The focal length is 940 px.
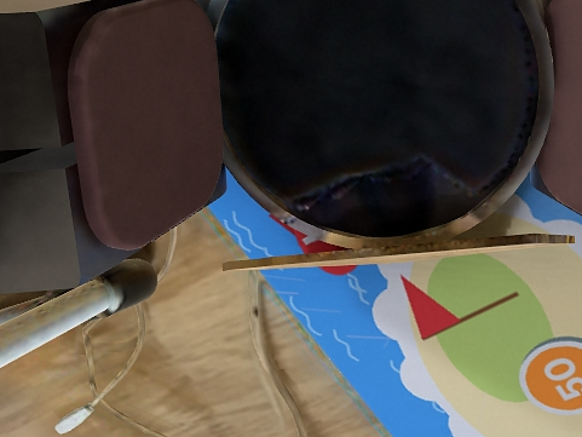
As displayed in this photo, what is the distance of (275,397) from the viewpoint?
23.44 inches

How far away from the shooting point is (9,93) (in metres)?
0.106

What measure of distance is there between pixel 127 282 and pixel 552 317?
0.345 meters

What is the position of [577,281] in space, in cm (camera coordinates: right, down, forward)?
(6.0, 1.3, 19.2)

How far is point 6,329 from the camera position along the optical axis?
1.416 feet

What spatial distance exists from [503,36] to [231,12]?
0.039 m

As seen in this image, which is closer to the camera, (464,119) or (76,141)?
(76,141)

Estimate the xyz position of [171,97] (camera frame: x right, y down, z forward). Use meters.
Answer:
(-0.016, -0.016, 0.124)

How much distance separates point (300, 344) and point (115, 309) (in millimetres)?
124

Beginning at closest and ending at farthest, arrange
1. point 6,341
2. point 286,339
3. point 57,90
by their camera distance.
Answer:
point 57,90 < point 6,341 < point 286,339

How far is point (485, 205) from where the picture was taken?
138 millimetres

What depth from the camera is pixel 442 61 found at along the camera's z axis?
132mm

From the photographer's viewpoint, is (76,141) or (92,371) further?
(92,371)

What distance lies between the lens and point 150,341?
0.597 meters

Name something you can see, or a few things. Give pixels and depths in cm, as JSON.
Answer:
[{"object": "cream cord", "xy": [257, 337], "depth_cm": 57.0}]

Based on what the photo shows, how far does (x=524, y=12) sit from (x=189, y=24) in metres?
0.045

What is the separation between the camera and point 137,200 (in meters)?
0.120

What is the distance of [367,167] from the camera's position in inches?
5.59
